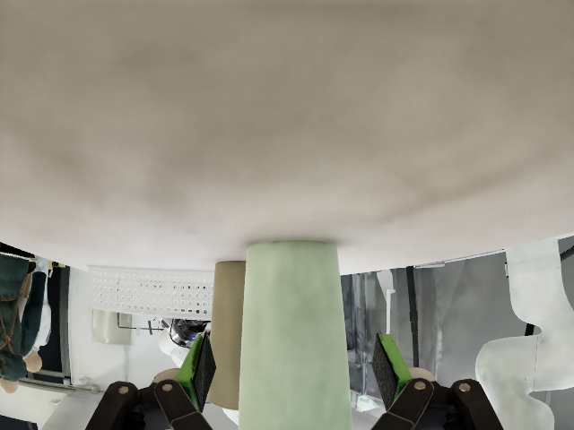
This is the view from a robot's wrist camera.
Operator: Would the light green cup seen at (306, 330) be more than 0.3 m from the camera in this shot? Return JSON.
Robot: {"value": false}
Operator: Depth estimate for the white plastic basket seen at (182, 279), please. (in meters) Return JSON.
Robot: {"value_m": 0.606}
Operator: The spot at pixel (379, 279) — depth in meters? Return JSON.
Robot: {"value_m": 1.457}
